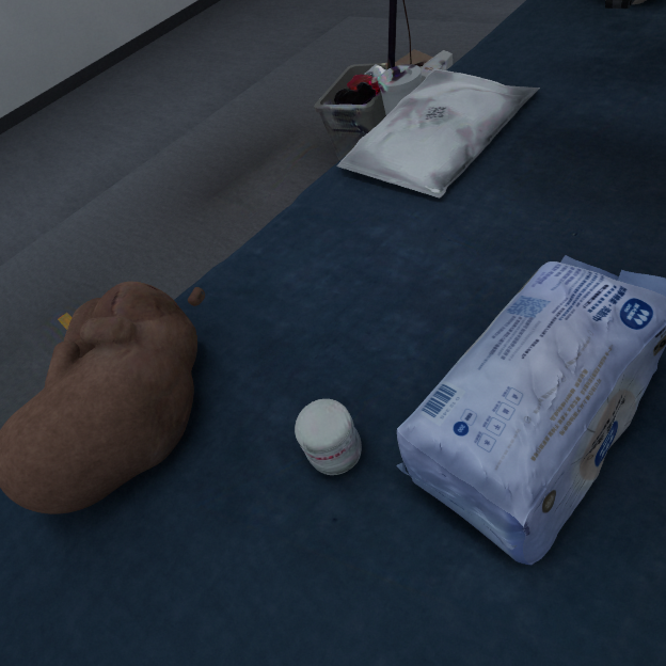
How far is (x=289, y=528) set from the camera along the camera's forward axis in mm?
398

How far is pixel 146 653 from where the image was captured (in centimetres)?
36.4

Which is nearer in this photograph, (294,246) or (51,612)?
(51,612)

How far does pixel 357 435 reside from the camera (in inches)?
16.51

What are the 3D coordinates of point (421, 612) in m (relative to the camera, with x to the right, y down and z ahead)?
(0.066, 0.208, 0.334)

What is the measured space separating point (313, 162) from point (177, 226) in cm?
69.2

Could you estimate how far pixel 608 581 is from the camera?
1.038 ft

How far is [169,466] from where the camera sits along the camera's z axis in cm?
46.9

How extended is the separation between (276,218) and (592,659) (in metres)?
0.61

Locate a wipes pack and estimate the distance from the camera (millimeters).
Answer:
(551, 375), 315 millimeters

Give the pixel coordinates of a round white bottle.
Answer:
(323,465)

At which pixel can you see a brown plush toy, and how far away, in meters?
[128,379], 0.422 meters

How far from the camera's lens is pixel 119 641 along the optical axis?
375mm

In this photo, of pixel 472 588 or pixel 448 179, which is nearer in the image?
pixel 472 588

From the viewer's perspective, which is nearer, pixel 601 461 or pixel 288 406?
pixel 601 461

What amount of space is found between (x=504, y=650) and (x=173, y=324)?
40.9 cm

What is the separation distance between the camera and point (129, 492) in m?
0.46

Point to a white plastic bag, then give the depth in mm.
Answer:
(414, 152), 659 mm

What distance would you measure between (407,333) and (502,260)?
0.14 m

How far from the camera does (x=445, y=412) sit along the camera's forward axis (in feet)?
1.08

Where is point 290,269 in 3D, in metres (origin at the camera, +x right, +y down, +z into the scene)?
(-0.055, -0.083, 0.613)
